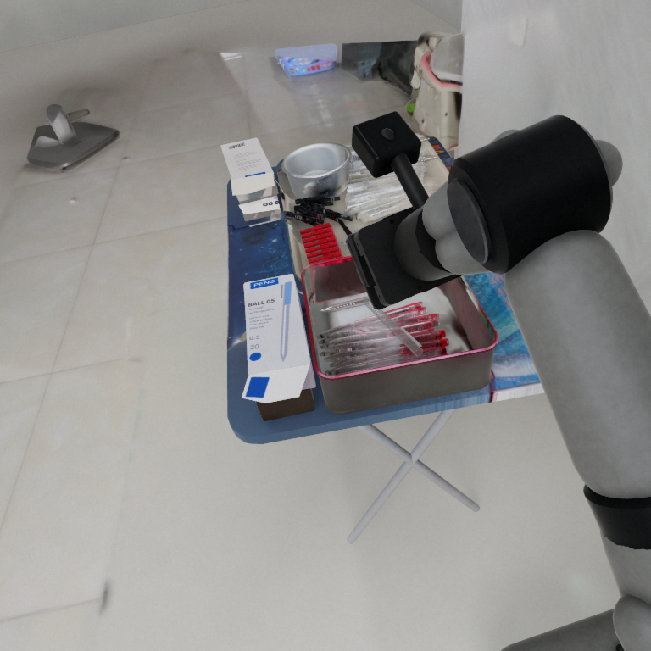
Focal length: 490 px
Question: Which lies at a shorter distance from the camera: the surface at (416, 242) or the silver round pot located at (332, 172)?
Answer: surface at (416, 242)

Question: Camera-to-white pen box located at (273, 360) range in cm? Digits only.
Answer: 46.1

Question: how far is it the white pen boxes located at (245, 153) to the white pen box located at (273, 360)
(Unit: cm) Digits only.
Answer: 46.9

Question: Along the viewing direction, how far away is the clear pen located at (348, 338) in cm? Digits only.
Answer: 53.8

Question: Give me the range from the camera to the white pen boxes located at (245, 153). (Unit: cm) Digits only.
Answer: 79.8

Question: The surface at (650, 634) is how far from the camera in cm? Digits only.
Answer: 21.6

